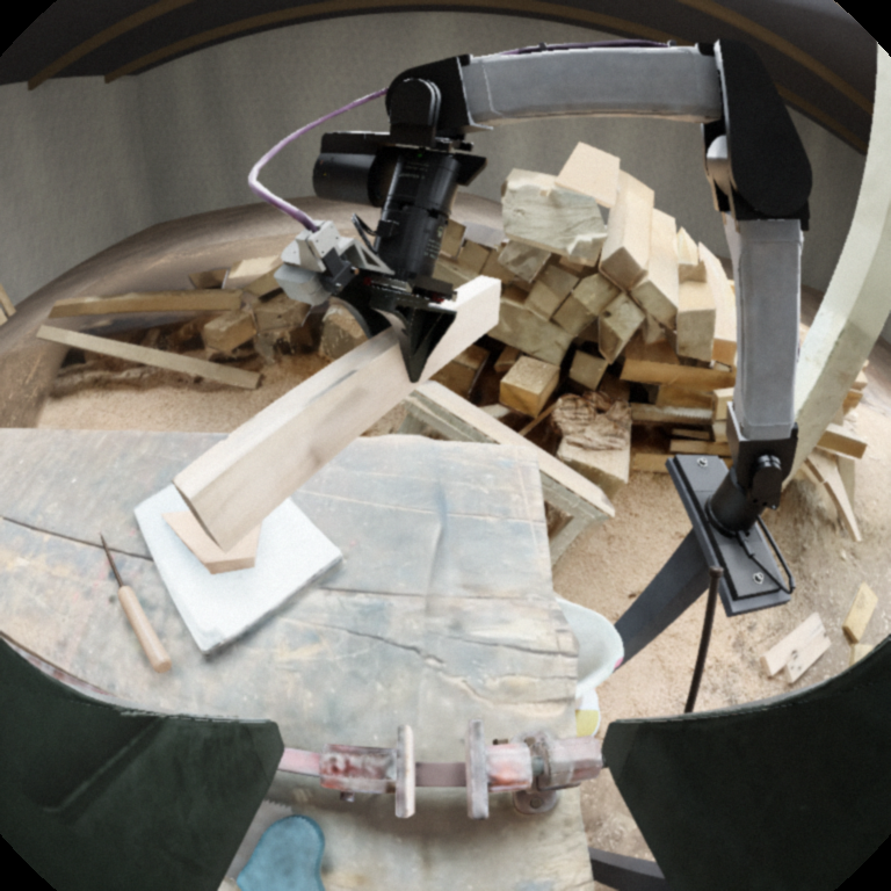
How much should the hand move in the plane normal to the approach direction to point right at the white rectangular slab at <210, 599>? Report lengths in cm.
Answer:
To center the white rectangular slab at <210, 599> on the tool axis, the gripper moves 22.4 cm to the left and 9.7 cm down.
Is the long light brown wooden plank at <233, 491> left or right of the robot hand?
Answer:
I'd say left.
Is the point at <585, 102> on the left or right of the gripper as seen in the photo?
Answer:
Hmm, right.
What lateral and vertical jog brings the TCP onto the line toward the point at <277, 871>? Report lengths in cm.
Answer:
11.6 cm to the left and 23.2 cm down should do it.
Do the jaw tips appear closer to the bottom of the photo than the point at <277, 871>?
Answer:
No.
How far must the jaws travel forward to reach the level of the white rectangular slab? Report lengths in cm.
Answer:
23.5 cm.
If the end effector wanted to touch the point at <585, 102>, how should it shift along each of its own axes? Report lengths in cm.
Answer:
The fingertips will meet the point at <585, 102> after a gripper-frame move of 9.7 cm to the right, 29.5 cm up and 14.1 cm forward.
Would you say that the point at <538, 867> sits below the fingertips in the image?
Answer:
Yes.
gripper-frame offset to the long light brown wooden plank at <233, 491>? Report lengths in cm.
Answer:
In the end effector's own frame, reaching the long light brown wooden plank at <233, 491> takes a move of 14.1 cm to the left, 2.5 cm up and 16.6 cm forward.
